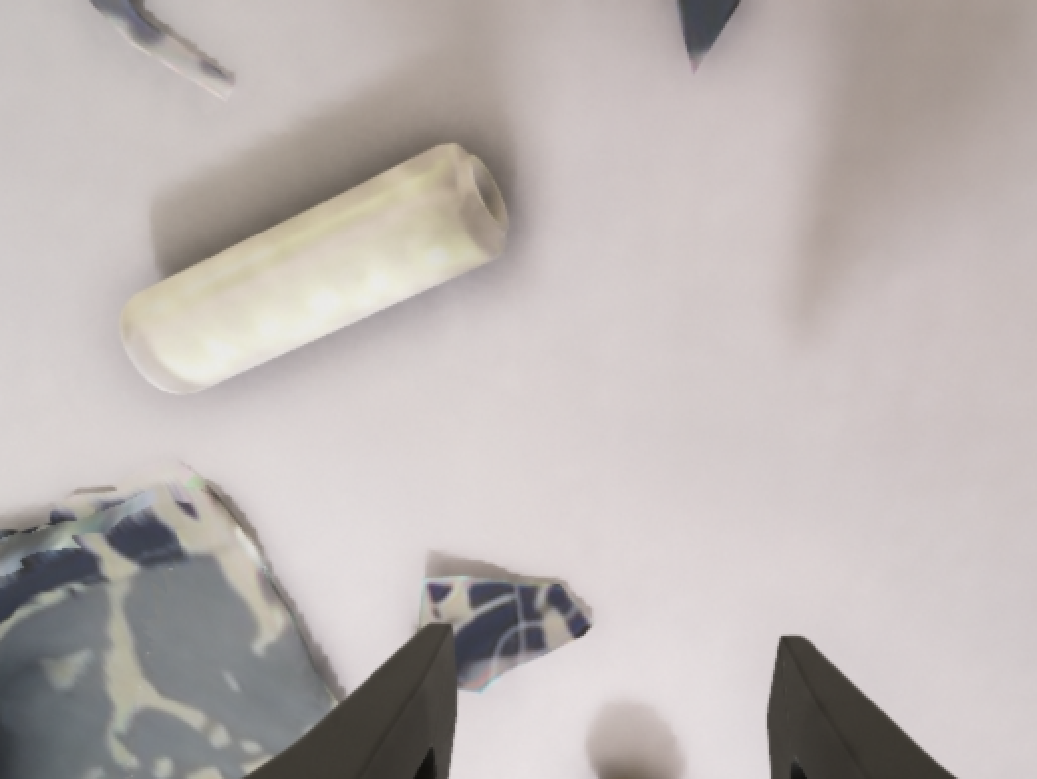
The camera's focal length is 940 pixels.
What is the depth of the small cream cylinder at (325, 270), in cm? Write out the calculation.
Actual size ≈ 5.7 cm
Edge pixels: (134, 363), (496, 187)
Apparent size = √((496 - 134)² + (363 - 187)²) = 403 px
Depth = focal length × actual size / apparent size = 940 × 5.7 / 403 = 13.3 cm
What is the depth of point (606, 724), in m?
0.169
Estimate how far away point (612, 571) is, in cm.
15.6
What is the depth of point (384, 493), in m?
0.156
